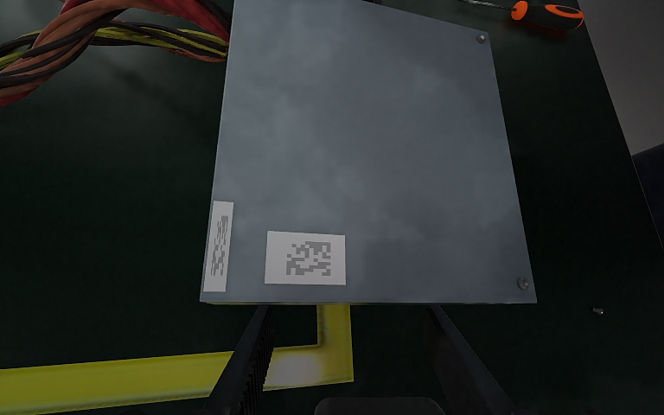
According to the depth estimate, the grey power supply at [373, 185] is 138 mm from the camera.
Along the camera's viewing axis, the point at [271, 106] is 136 mm out.
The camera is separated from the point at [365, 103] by 149 mm.
